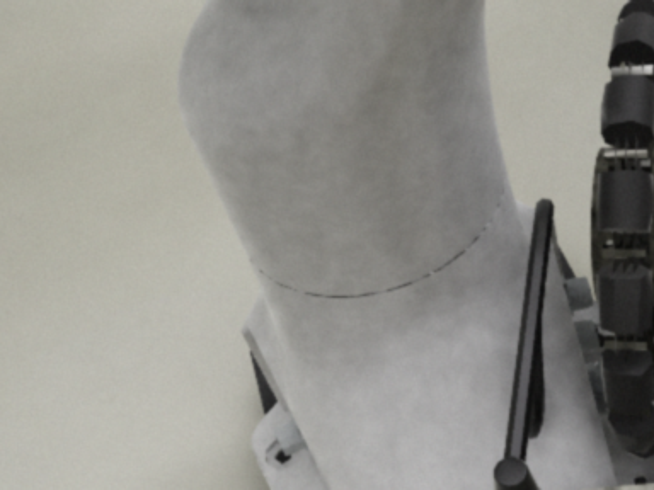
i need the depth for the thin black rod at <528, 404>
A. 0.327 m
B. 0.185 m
A. 0.327 m
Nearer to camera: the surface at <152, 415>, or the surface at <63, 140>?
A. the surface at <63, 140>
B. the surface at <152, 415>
B. the surface at <152, 415>
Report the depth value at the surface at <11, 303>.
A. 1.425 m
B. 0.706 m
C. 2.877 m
B. 0.706 m
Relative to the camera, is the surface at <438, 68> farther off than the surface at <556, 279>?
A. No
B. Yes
A. No
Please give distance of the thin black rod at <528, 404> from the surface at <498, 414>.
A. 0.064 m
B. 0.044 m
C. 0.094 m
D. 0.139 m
C. 0.094 m
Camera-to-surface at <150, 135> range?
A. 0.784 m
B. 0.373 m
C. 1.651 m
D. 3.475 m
A. 0.784 m
